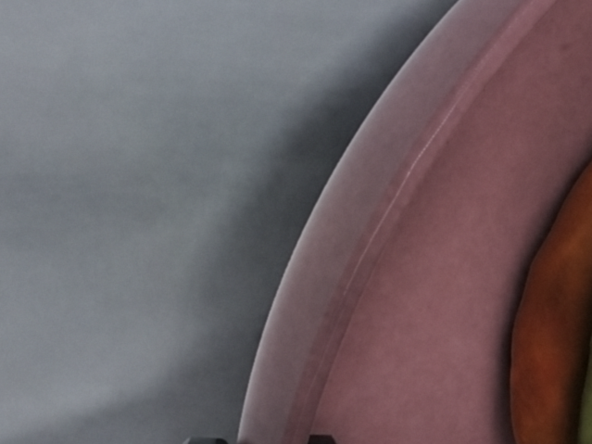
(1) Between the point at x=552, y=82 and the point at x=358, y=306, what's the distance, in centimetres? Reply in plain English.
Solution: Taking depth into account, the point at x=552, y=82 and the point at x=358, y=306 are 4.9 cm apart.
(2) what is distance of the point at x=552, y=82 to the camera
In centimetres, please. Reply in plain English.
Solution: The camera depth at the point at x=552, y=82 is 14.0 cm.
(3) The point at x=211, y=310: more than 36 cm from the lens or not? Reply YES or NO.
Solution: NO.
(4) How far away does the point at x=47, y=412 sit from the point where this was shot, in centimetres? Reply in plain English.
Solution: Seen from the camera, the point at x=47, y=412 lies at a depth of 14.8 cm.
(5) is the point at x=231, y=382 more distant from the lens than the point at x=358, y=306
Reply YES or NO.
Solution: YES.
